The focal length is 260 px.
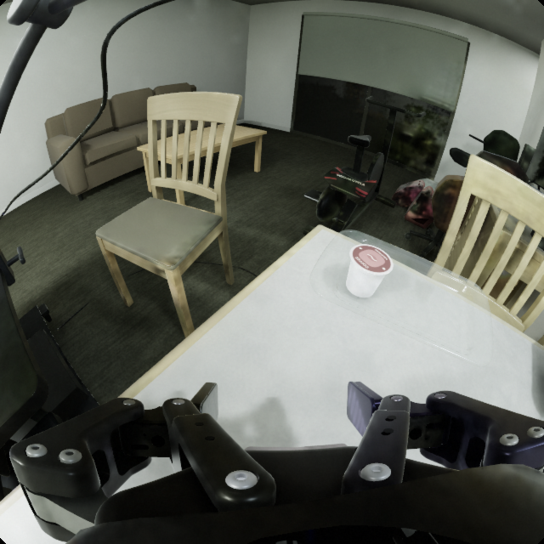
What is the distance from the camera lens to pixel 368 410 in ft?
0.316

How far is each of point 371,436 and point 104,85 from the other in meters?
0.217

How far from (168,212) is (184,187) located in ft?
0.385

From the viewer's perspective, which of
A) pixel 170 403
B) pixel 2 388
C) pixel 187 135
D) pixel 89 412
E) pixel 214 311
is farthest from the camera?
pixel 214 311

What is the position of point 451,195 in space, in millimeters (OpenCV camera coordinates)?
(1120, -479, 1320)

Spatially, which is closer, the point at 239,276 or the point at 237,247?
the point at 239,276

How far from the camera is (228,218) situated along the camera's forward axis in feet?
5.832

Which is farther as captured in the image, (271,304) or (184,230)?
(184,230)

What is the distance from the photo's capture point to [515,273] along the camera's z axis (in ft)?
1.661

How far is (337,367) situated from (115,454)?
19.7 cm

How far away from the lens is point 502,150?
1.106 meters

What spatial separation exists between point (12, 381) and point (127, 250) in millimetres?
691

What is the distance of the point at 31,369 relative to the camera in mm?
197

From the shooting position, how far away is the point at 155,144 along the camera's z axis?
0.942 meters

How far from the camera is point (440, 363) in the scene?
22.7 centimetres

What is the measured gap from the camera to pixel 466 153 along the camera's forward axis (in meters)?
1.165

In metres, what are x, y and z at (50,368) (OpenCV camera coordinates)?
(-0.784, 0.342, 0.650)

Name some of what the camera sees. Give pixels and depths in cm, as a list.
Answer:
- chair (152, 230): 88.2 cm
- clear plastic tray (457, 303): 28.7 cm
- white coffee pod (376, 268): 25.6 cm
- exercise bike (344, 177): 135.0 cm
